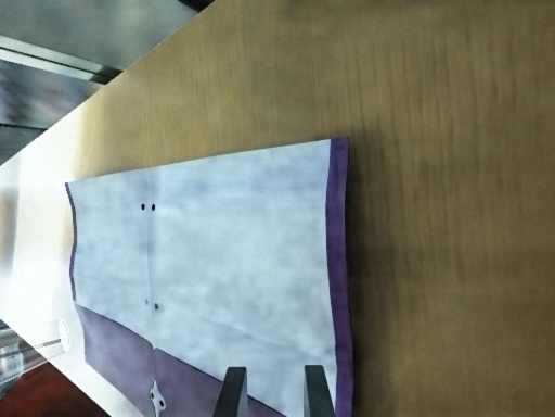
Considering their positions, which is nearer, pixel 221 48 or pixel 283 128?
pixel 283 128

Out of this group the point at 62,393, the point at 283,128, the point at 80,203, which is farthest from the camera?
the point at 62,393

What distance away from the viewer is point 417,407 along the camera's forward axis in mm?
160

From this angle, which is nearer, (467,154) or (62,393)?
(467,154)

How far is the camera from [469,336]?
0.469ft

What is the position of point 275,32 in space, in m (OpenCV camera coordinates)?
(-0.001, -0.122, 0.203)

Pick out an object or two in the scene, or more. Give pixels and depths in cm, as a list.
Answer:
- clear plastic cup [16, 356]: 45.6 cm

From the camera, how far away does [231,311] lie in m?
0.249

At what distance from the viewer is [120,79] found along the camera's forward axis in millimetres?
345

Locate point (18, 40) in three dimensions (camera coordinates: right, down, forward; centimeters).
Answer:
(-30.4, -19.7, 34.5)

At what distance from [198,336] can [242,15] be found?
10.72 inches

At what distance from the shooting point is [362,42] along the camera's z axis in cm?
16.6

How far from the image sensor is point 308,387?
9.3 centimetres

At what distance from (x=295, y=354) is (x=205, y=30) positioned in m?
0.267

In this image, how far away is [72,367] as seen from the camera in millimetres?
526

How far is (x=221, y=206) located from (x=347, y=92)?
0.131 m

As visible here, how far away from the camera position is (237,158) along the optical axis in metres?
0.232

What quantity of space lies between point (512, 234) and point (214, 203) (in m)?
0.199
